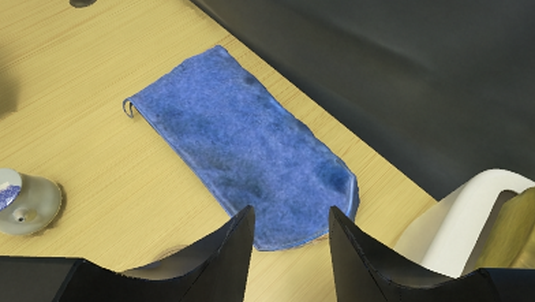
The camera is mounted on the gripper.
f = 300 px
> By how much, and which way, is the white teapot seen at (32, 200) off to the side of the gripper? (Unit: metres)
0.334 to the left
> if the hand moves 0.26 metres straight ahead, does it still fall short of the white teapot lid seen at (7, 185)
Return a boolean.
False
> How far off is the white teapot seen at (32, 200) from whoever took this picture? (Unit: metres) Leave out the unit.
0.391
